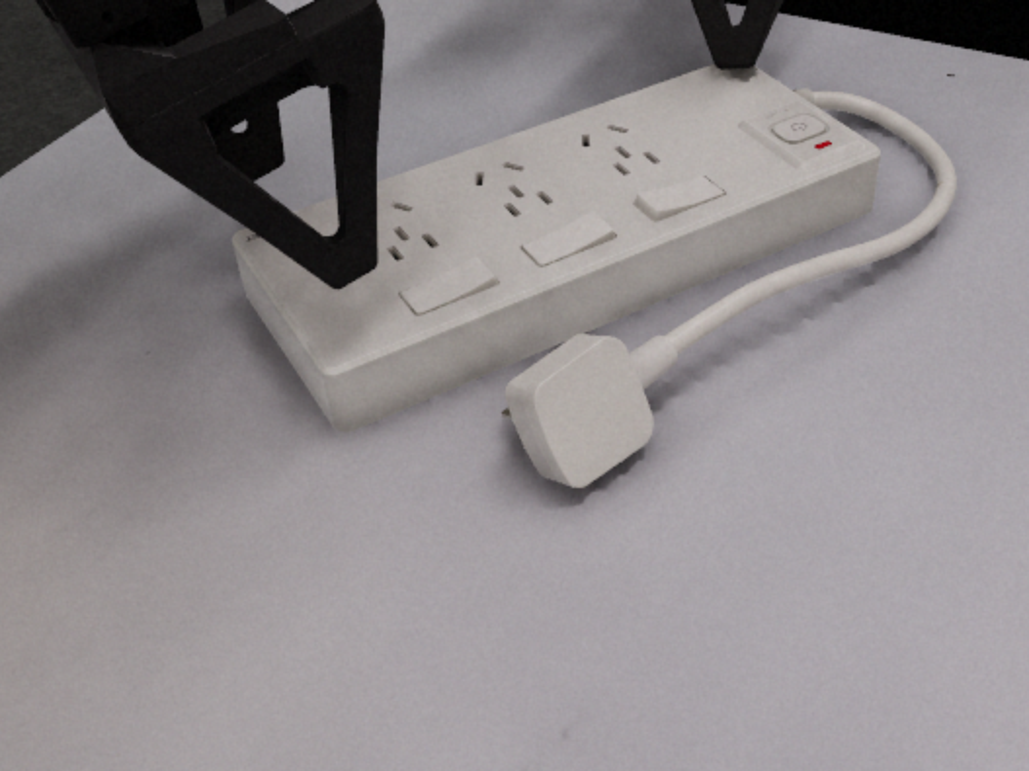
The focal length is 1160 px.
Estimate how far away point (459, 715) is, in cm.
28.9
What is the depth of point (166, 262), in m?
0.42
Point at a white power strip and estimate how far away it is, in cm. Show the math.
Location: (518, 274)
Edges: (275, 337), (856, 133)
Apparent size = √((856 − 275)² + (337 − 133)²) = 616 px
Real size ≈ 21.3 cm
Depth = focal length × real size ÷ apparent size = 1160 × 21.3 ÷ 616 = 40.1 cm
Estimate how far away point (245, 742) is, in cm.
28.6
